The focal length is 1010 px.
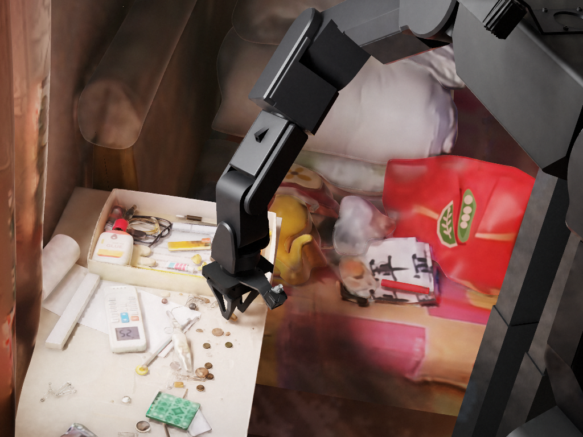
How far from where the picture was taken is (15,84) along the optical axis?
102.3 centimetres

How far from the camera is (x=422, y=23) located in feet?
3.978

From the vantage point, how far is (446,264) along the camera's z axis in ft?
7.602

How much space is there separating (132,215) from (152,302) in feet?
0.774

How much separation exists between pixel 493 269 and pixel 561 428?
1.214 meters

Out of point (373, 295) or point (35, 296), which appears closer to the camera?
point (35, 296)

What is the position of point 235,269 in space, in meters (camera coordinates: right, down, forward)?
(-0.087, 0.080, 1.563)

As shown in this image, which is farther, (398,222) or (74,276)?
(398,222)

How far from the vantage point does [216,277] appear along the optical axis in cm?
158.6

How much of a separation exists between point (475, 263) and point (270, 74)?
93.9cm

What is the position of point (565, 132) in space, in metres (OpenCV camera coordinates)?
(0.265, -0.084, 0.976)

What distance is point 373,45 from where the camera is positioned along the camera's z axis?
136.4 centimetres

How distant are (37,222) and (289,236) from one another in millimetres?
1153

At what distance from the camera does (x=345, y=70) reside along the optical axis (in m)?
1.524

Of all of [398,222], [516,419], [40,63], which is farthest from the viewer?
[398,222]

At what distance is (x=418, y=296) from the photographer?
88.56 inches

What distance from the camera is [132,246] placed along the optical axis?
175.8cm
